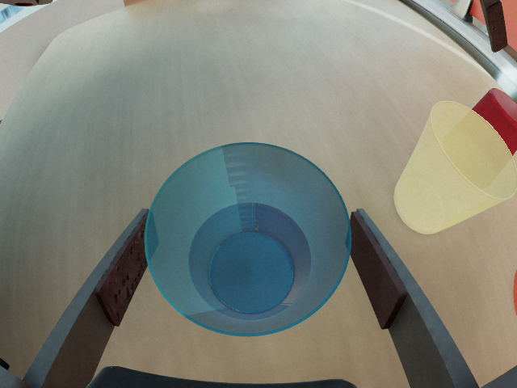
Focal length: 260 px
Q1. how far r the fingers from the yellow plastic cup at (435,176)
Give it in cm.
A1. 11

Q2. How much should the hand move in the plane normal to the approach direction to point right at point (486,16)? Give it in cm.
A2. 19 right, 15 up

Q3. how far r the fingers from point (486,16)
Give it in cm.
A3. 25

